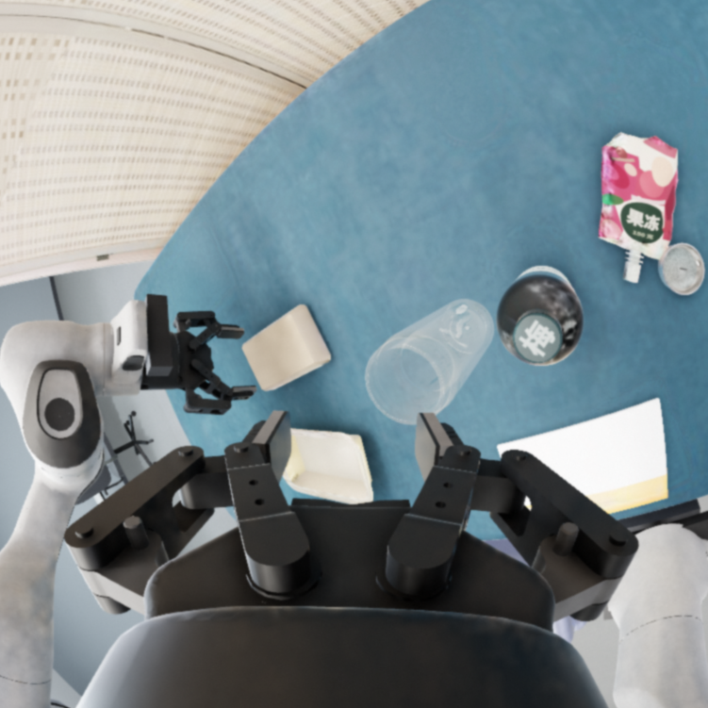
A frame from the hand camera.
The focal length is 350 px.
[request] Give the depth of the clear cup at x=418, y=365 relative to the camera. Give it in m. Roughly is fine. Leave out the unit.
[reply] 0.32
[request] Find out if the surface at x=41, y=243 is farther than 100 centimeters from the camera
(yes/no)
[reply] No
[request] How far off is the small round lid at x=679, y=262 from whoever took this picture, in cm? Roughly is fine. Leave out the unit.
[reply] 23
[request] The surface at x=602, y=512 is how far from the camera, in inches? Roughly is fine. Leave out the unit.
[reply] 3
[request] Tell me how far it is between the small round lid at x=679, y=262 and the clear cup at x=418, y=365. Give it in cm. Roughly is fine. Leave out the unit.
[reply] 30
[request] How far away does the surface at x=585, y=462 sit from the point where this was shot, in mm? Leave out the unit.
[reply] 341
